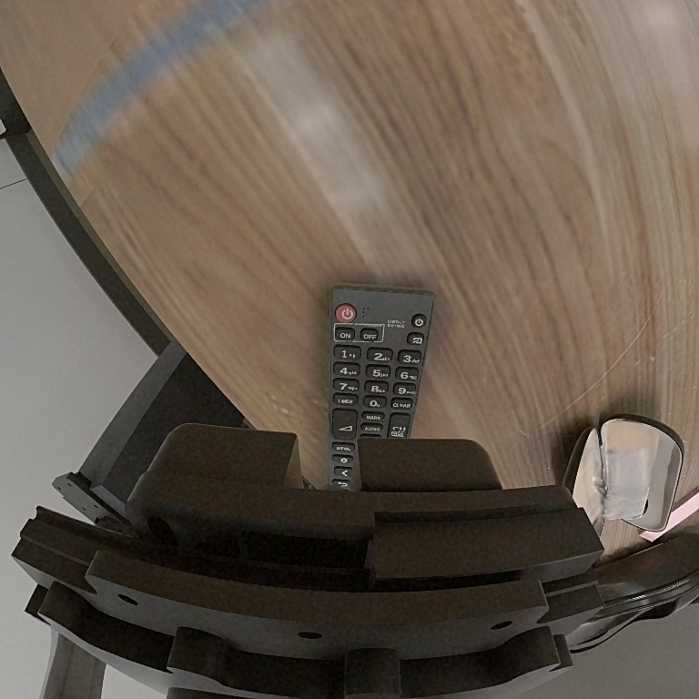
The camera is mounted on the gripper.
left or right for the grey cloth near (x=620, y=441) right
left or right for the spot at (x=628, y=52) right
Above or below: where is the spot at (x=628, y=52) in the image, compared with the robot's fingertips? above
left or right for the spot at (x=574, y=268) right
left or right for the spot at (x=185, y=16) left
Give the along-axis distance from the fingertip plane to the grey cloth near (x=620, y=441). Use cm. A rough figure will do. 3
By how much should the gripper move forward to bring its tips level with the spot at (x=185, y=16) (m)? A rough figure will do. 0.03
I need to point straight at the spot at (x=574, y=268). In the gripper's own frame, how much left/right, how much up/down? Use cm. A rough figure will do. 11 to the right and 10 up
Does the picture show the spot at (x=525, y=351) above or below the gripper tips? above
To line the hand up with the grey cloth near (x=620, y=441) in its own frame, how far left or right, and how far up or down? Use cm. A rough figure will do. 18 to the right and 1 down
